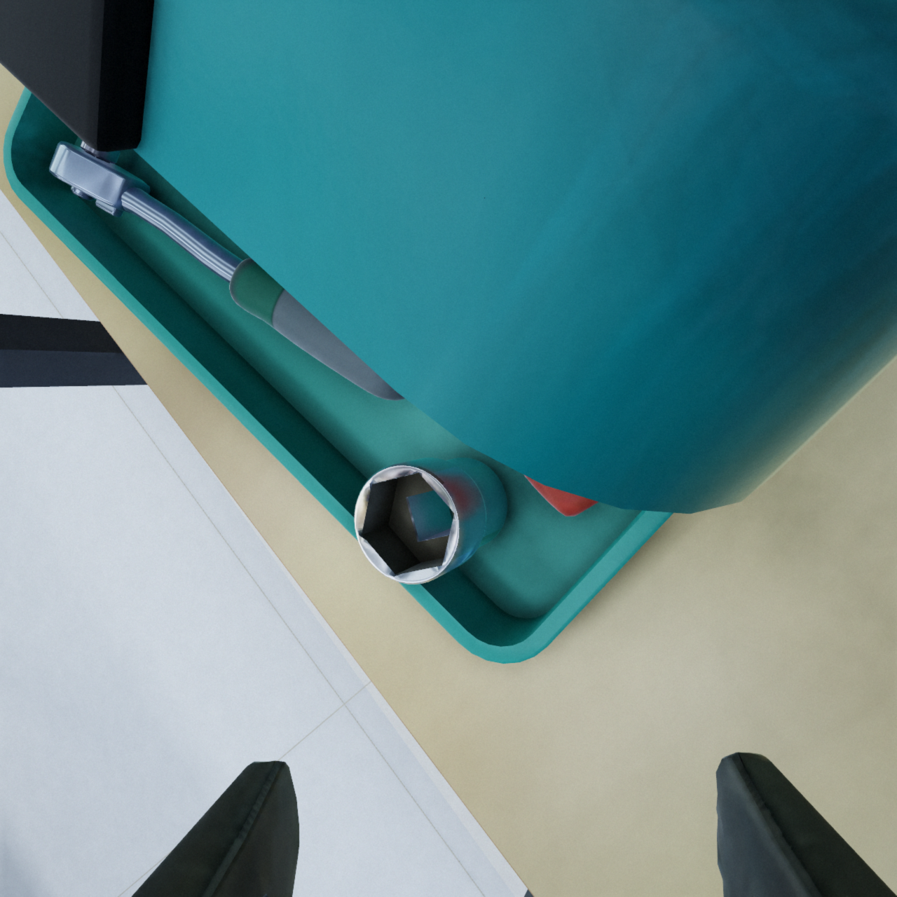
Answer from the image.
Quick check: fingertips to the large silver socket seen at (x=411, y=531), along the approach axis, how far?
10.8 cm
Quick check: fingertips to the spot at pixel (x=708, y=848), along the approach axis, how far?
7.1 cm
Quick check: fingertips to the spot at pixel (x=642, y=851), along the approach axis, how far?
7.5 cm
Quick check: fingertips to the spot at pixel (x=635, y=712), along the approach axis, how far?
9.2 cm
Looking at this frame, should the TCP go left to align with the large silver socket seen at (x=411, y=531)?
Yes
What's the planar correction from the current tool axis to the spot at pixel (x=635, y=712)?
Right by 4.4 cm, down by 8.5 cm
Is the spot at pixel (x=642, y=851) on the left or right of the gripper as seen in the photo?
Right
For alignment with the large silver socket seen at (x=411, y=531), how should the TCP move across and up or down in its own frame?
Left by 2.1 cm, down by 3.5 cm
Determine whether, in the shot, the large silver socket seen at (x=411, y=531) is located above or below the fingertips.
Above
